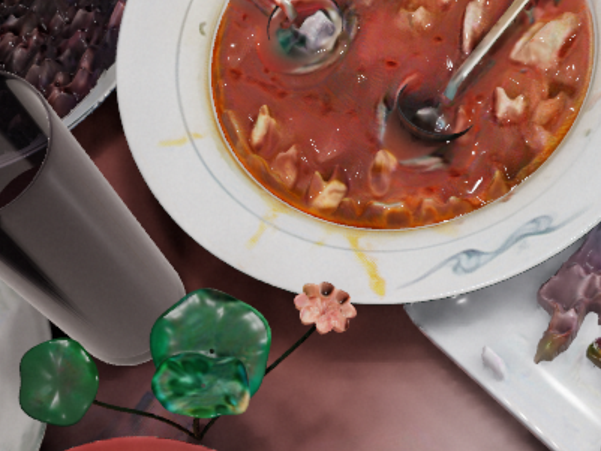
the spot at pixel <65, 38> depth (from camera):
101 cm
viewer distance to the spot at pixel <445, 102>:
90 cm
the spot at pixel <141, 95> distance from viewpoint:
92 cm
